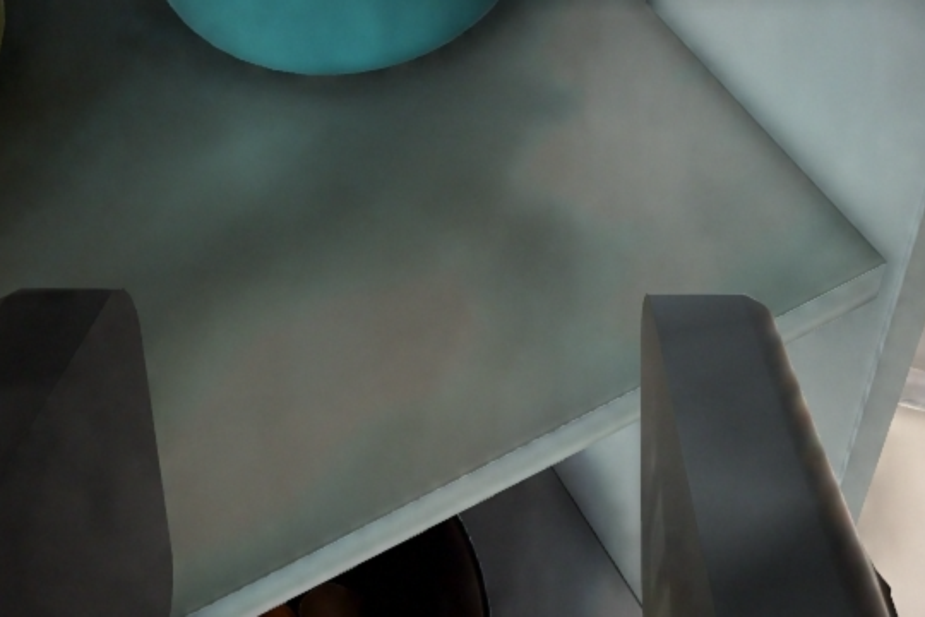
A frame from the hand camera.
Prompt: Pixel (576, 611) — left of the gripper or not?
Response: no

Prompt: From the wrist camera view, how far is pixel (425, 374) from the fingertips?
Response: approx. 11.0 cm

Prompt: How far must the end effector move forward until its tips are level with pixel (576, 611)?
Response: approx. 26.3 cm

